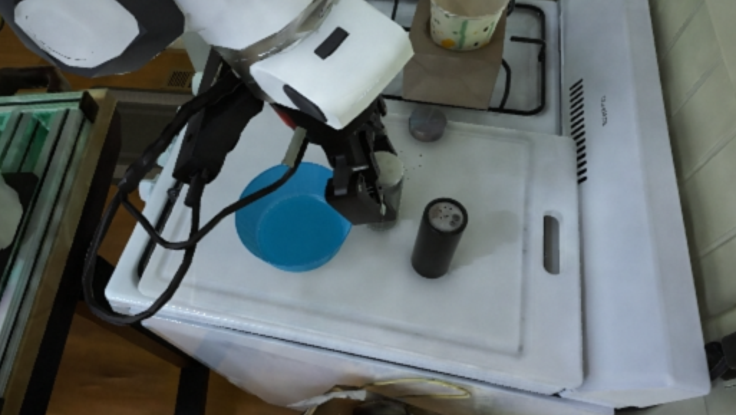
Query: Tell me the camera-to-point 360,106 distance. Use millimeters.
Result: ~247 mm
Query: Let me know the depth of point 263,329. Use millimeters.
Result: ~472 mm
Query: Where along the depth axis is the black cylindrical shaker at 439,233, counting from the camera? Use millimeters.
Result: ~377 mm
